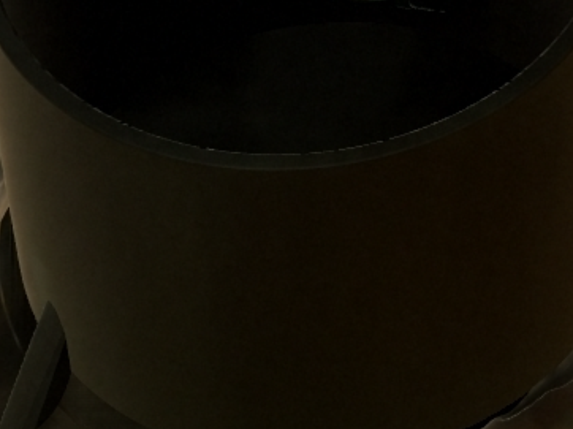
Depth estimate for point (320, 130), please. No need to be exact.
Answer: 0.57 m.
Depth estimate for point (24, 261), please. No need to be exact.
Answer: 0.54 m.
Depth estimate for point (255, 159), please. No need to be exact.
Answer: 0.48 m.
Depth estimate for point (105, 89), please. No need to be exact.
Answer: 0.57 m.
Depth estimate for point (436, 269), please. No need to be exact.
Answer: 0.50 m.
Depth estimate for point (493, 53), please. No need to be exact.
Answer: 0.57 m.
